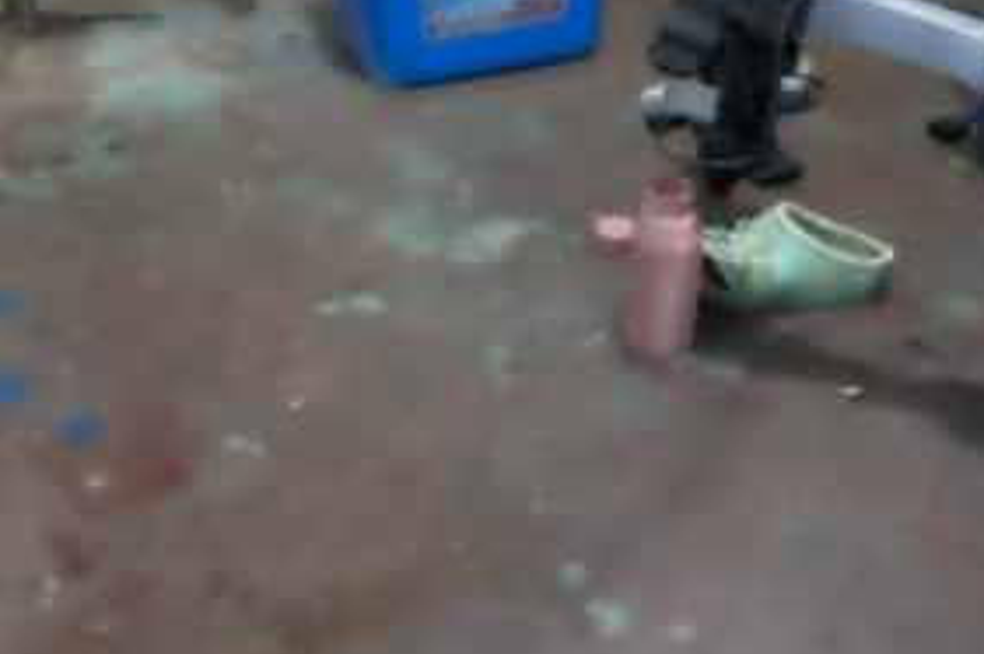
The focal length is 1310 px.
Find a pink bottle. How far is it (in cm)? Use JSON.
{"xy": [660, 253], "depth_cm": 138.0}
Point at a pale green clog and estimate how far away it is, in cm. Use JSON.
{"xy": [849, 271], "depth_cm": 151.7}
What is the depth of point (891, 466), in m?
1.325
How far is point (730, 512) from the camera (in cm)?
127.2
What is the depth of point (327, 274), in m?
1.605
